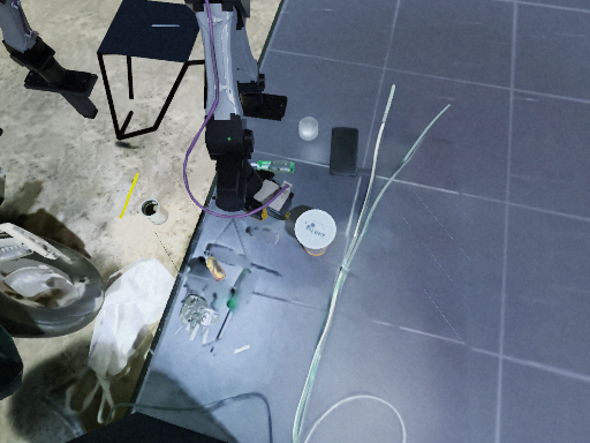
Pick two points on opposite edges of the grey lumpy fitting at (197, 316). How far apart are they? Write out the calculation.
Physical size ~ 9.7 cm
Edges: (188, 338), (205, 298)
Size in the image = sqrt((205 - 188)**2 + (338 - 298)**2) = 43 px
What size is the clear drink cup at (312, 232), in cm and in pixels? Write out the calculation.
Physical size ~ 8.9 cm
Edges: (301, 244), (330, 215)
Size in the image = sqrt((330 - 301)**2 + (244 - 215)**2) = 41 px
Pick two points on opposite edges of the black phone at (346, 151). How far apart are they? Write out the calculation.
Physical size ~ 7.7 cm
Edges: (330, 150), (358, 152)
Size in the image = sqrt((358 - 330)**2 + (152 - 150)**2) = 28 px
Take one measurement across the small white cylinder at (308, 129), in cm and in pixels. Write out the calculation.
Physical size ~ 6.7 cm
Edges: (308, 116), (308, 140)
Size in the image = 140 - 116 = 24 px
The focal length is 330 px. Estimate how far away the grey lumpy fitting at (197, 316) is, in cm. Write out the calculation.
Distance = focal length * physical size / size in the image = 330 * 9.7 / 43 = 74.4 cm
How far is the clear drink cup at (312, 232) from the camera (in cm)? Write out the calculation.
Distance = focal length * physical size / size in the image = 330 * 8.9 / 41 = 71.6 cm
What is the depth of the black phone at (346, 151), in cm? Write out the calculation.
Distance = focal length * physical size / size in the image = 330 * 7.7 / 28 = 90.8 cm
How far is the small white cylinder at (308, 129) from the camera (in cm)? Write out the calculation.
Distance = focal length * physical size / size in the image = 330 * 6.7 / 24 = 92.1 cm
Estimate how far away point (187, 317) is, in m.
0.755
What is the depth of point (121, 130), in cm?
105.5
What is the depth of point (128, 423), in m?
0.638
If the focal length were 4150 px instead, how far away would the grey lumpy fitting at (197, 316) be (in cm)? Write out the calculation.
Distance = focal length * physical size / size in the image = 4150 * 9.7 / 43 = 936.2 cm
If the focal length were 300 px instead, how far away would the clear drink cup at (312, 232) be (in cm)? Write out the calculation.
Distance = focal length * physical size / size in the image = 300 * 8.9 / 41 = 65.1 cm
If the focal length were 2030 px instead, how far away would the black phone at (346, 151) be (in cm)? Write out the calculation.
Distance = focal length * physical size / size in the image = 2030 * 7.7 / 28 = 558.2 cm
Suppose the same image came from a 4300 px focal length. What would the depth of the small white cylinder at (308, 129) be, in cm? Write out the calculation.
Distance = focal length * physical size / size in the image = 4300 * 6.7 / 24 = 1200.4 cm
